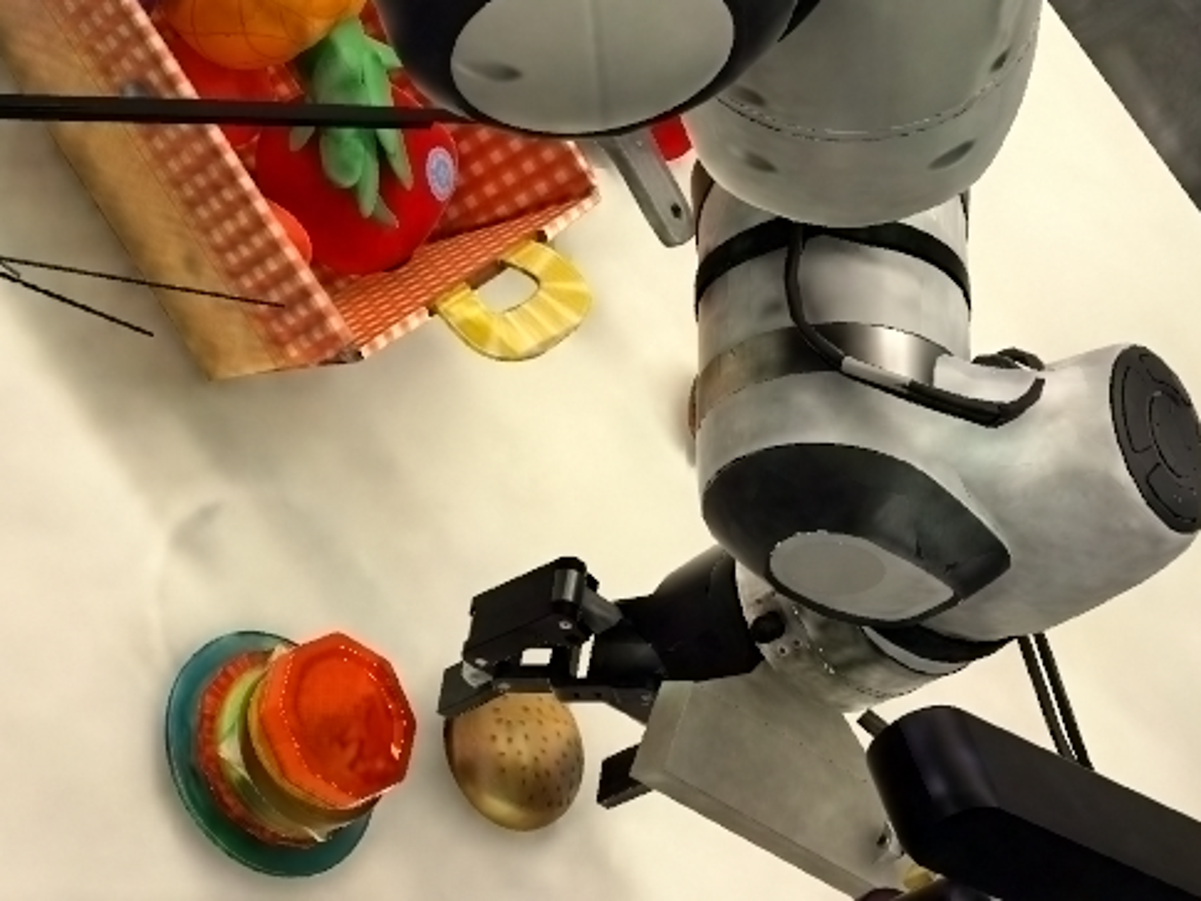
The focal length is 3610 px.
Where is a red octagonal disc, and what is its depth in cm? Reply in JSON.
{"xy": [340, 691], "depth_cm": 136.0}
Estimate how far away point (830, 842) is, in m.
1.318
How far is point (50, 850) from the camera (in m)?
1.319
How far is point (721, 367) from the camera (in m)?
1.234
